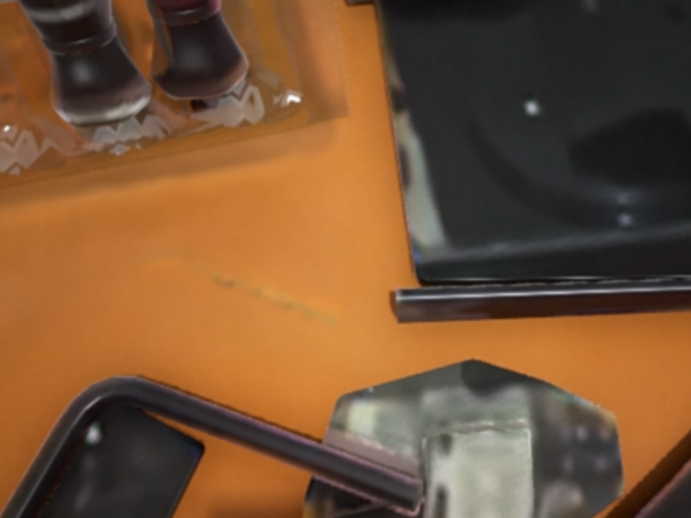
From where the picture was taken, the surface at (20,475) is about 14.2 cm away.
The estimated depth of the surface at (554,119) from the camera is 16.5 cm.
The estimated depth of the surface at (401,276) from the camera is 15.5 cm.
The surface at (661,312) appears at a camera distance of 14.7 cm.
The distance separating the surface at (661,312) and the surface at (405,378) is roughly 4.8 cm.
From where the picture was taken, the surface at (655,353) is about 14.3 cm away.
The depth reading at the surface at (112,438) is 14.1 cm.
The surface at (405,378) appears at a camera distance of 14.3 cm.
